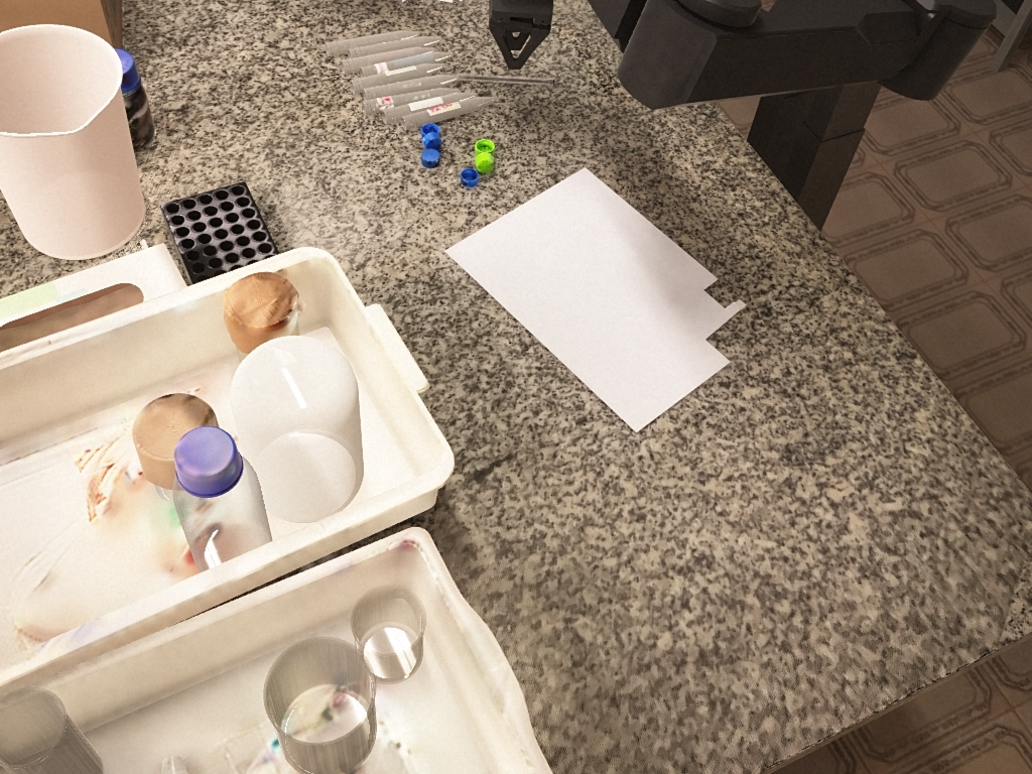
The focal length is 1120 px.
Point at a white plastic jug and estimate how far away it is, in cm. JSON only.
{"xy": [55, 196], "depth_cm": 108.0}
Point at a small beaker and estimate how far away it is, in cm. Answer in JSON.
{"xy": [379, 610], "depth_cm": 93.2}
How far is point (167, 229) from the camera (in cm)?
119.4
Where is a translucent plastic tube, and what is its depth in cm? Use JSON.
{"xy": [389, 47], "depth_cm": 137.1}
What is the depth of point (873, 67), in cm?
110.9
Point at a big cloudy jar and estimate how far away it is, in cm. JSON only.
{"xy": [303, 427], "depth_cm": 88.8}
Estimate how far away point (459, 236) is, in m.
1.224
